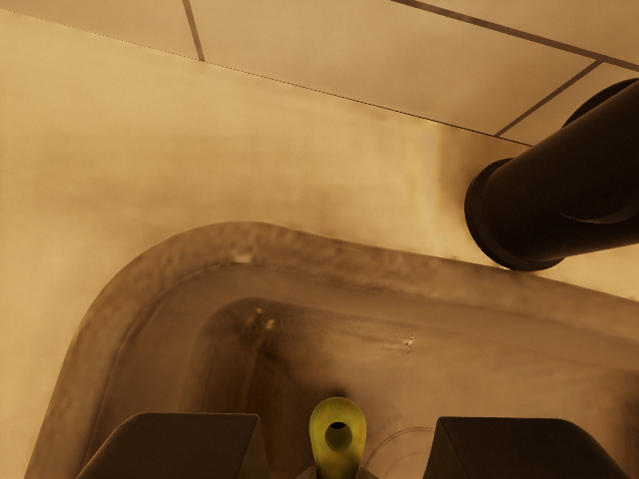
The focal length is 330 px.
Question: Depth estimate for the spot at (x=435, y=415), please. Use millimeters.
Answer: The depth is 151 mm.

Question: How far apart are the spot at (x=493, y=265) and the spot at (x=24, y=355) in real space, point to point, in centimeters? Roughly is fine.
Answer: About 13 cm, straight-line.

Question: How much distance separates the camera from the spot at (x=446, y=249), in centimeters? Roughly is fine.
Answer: 10 cm or so.

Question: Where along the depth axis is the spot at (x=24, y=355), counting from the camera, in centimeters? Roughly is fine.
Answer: It's 8 cm away.

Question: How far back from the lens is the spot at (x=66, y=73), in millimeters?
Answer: Roughly 95 mm from the viewpoint.

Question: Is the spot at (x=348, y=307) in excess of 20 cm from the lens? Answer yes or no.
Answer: no

